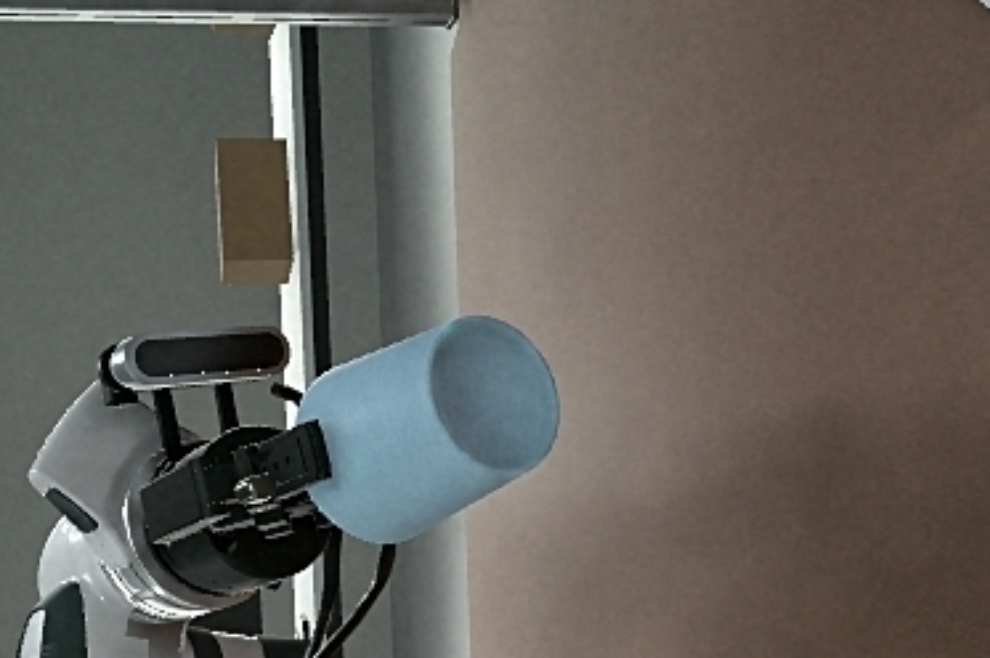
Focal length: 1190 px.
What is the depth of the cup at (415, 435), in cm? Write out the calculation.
Actual span ≈ 8.7 cm
Endpoints: (332, 469), (554, 381)
Span in pixels = √((554 − 332)² + (469 − 381)²) = 239 px
Distance from the camera = focal length × actual span ÷ span in pixels = 1190 × 8.7 ÷ 239 = 43.3 cm
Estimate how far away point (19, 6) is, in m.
1.19
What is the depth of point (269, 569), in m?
0.55
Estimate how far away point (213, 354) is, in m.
0.58
